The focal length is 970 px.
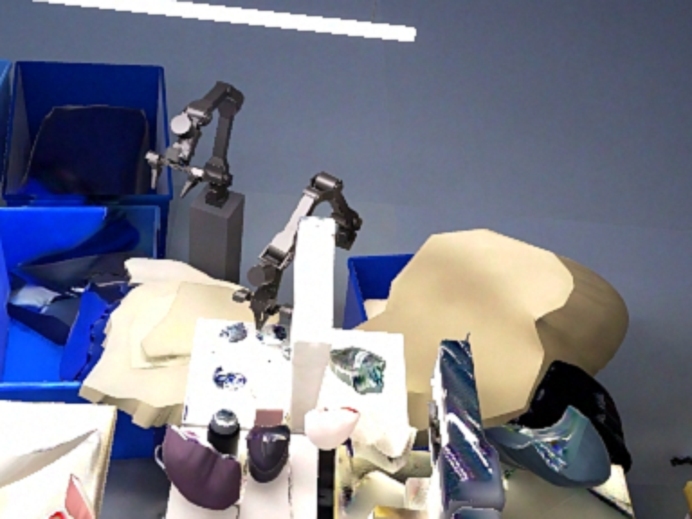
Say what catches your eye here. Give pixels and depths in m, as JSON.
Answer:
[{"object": "dark purple bag", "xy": [204, 469], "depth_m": 2.352}, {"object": "white machine", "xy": [307, 364], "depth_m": 2.437}]

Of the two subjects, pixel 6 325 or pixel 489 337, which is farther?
pixel 6 325

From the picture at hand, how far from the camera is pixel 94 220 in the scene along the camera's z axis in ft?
11.97

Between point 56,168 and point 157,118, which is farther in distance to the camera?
point 157,118

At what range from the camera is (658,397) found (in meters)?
3.88

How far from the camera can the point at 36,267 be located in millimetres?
3739

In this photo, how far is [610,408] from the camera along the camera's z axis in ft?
10.54

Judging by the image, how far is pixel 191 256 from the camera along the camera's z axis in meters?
3.40

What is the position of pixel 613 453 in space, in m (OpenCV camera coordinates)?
(0.858, 0.621, 3.077)

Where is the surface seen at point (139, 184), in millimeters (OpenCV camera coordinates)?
(-875, -317, 4112)

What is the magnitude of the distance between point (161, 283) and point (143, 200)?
1.694 ft

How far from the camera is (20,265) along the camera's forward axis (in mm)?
3738

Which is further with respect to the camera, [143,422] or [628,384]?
[628,384]

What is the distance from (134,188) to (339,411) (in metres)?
1.92

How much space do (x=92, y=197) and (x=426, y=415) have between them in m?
1.52

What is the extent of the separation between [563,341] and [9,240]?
206.5 centimetres

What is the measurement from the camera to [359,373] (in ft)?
9.02

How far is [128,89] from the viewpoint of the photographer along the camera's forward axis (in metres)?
4.33
